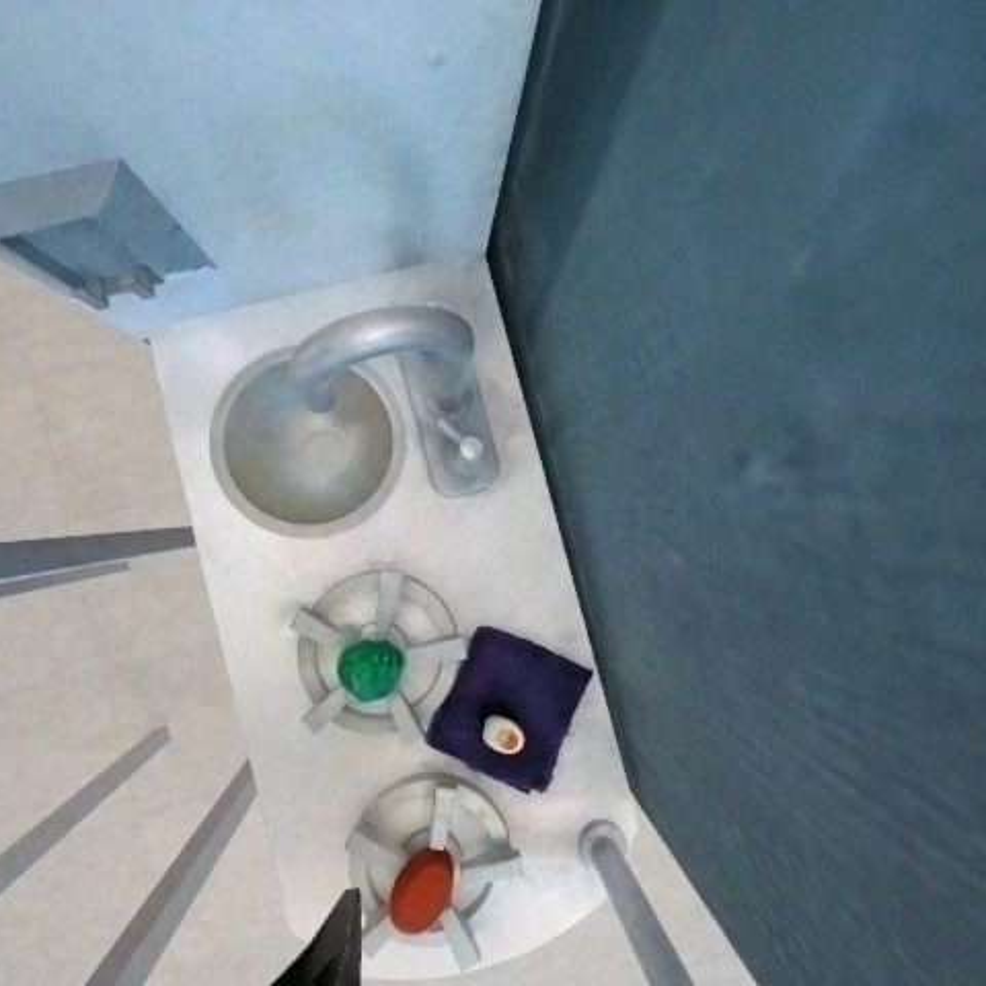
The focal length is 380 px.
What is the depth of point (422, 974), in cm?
30.9
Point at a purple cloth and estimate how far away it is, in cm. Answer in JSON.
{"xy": [512, 680], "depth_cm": 31.5}
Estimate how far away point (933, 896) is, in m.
0.102
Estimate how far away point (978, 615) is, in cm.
8.1
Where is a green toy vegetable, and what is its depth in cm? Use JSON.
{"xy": [368, 660], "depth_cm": 26.7}
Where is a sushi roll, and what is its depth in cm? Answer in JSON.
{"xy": [498, 736], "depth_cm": 28.3}
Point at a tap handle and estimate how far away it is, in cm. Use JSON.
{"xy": [473, 457], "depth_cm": 26.4}
